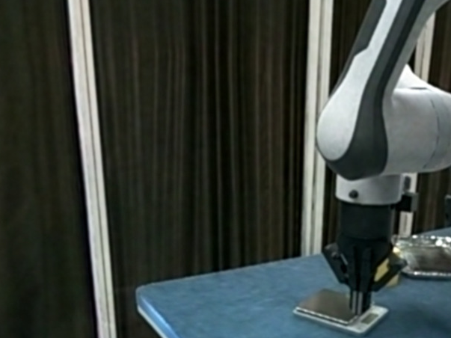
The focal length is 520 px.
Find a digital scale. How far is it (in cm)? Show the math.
Location: (334, 314)
Opposite edges: (305, 300), (377, 322)
Apparent span = sqrt((377 - 305)^2 + (322 - 300)^2) = 75 px
Actual span ≈ 12.5 cm
Distance from the camera = focal length * actual span / apparent span = 520 * 12.5 / 75 = 86.7 cm
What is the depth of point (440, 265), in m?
1.087
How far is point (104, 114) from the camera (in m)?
0.898
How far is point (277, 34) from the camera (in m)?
1.055
